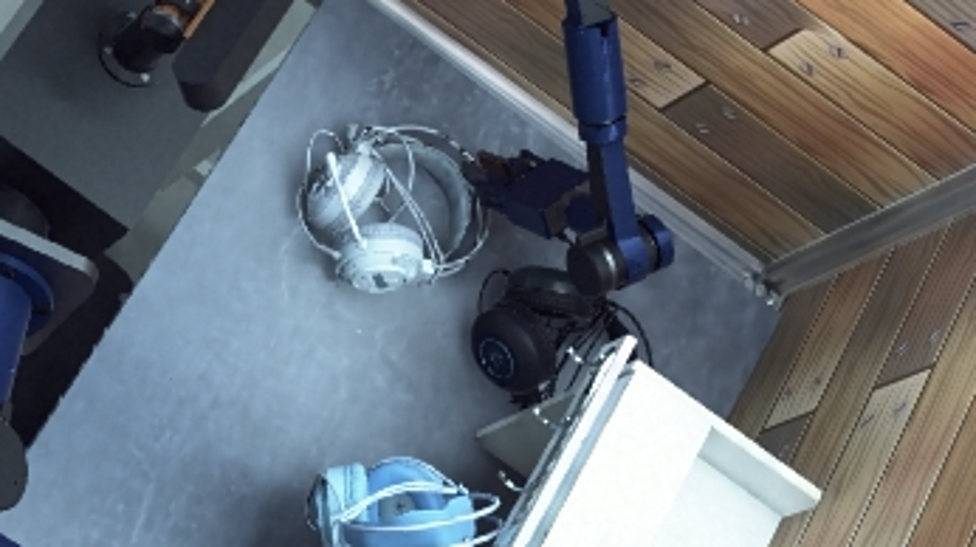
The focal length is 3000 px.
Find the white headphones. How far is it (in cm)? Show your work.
Location: (354, 173)
Opposite edges: (393, 127), (393, 290)
Size in pixels = 290 - 127 = 163 px
Physical size ~ 19.5 cm
Distance from the camera = focal length * physical size / size in pixels = 3000 * 19.5 / 163 = 358.9 cm
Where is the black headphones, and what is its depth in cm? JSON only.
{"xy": [509, 345], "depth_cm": 340.8}
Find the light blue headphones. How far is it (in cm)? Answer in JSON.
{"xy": [421, 520], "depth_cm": 304.3}
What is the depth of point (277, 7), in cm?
259.9
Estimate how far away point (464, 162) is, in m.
3.51
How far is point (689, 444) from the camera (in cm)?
310.7
